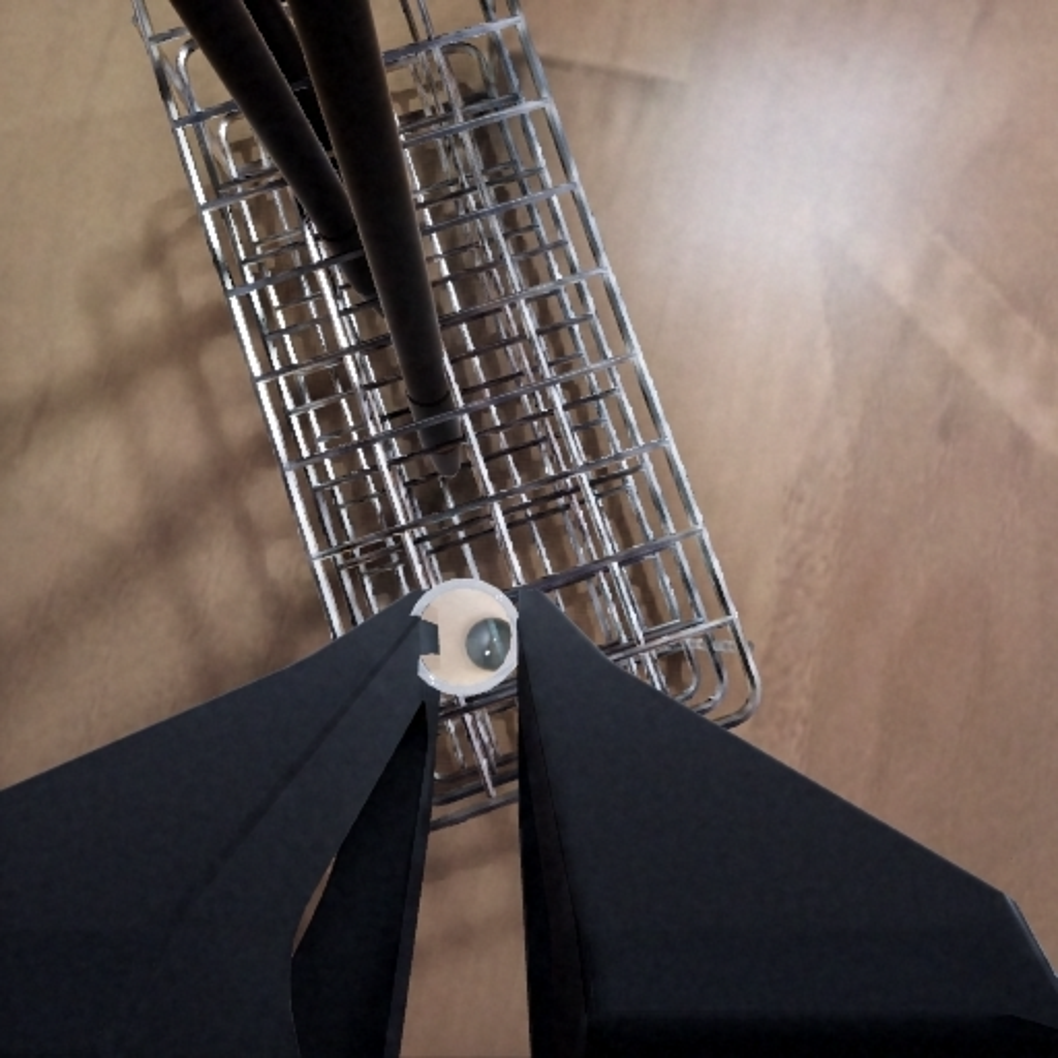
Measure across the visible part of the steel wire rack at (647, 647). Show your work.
Physical span: about 6.2 cm
Opposite edges: (262, 421), (621, 301)
Span in the image = sqrt((621 - 262)^2 + (421 - 301)^2) = 379 px
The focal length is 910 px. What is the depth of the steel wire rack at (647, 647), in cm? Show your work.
Depth = focal length * physical span / span in the image = 910 * 6.2 / 379 = 14.9 cm
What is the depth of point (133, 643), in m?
0.20
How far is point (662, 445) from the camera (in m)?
0.15
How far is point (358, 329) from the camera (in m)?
0.20
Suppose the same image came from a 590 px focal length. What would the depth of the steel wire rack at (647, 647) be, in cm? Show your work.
Depth = focal length * physical span / span in the image = 590 * 6.2 / 379 = 9.7 cm
